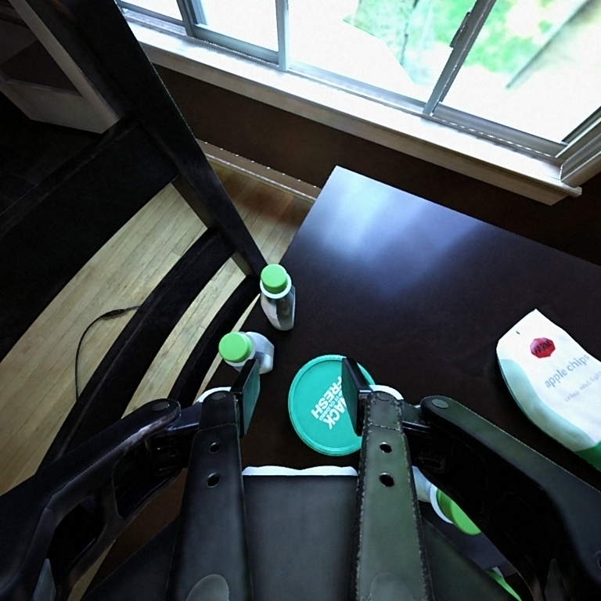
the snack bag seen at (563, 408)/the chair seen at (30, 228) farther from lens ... the snack bag
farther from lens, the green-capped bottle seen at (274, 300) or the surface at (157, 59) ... the surface at (157, 59)
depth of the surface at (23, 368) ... 102.8 cm
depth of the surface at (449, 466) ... 7.5 cm
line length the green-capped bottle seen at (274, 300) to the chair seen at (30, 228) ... 18.7 cm
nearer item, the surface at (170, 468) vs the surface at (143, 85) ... the surface at (170, 468)
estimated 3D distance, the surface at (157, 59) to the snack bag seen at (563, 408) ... 179.2 cm
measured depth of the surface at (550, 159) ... 76.8 cm
